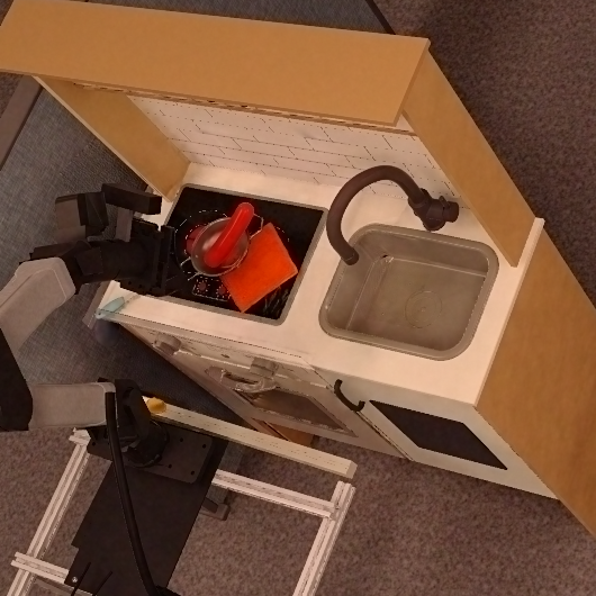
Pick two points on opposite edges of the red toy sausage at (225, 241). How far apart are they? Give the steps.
Actual size ≈ 11.4 cm
Opposite edges: (209, 266), (251, 204)
Size in the image = √((251 - 209)² + (266 - 204)²) = 75 px
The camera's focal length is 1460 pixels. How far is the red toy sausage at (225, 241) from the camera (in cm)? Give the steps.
Distance = focal length · actual size / size in the image = 1460 · 11.4 / 75 = 221.9 cm
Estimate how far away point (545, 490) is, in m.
2.265
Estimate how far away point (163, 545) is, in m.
1.989
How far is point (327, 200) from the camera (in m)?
2.161
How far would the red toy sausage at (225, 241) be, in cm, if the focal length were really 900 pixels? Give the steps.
Distance = focal length · actual size / size in the image = 900 · 11.4 / 75 = 136.8 cm
